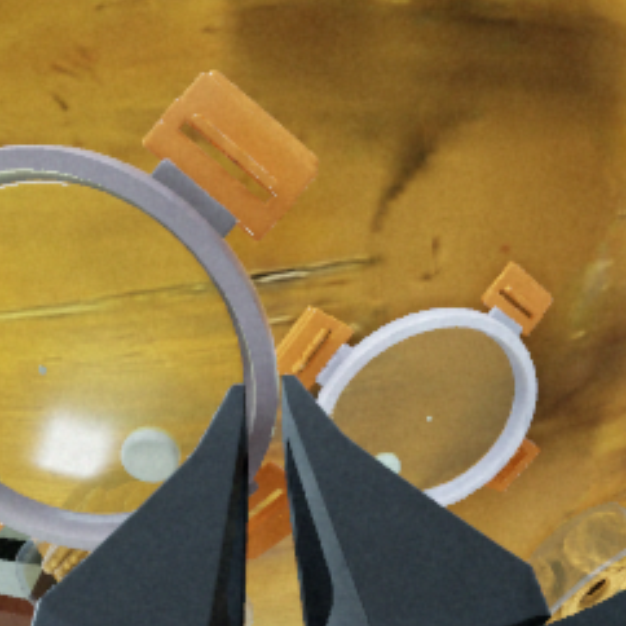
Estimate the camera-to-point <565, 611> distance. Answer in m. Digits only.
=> 0.245
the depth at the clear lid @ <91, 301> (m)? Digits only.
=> 0.103
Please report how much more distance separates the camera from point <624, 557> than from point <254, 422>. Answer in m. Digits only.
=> 0.128
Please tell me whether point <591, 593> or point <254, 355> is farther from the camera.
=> point <591, 593>
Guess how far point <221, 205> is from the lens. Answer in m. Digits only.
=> 0.099
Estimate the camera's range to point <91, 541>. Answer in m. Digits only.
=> 0.118
